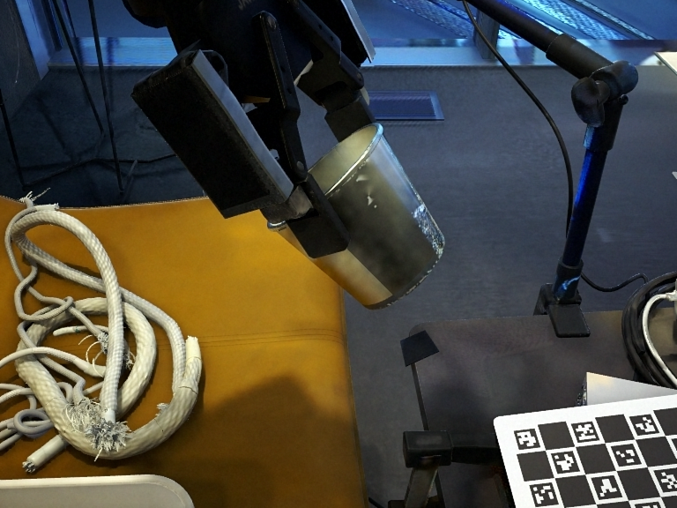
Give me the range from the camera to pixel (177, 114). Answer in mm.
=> around 215 mm
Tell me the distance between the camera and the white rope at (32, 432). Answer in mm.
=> around 509 mm
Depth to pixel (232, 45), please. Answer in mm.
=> around 233 mm
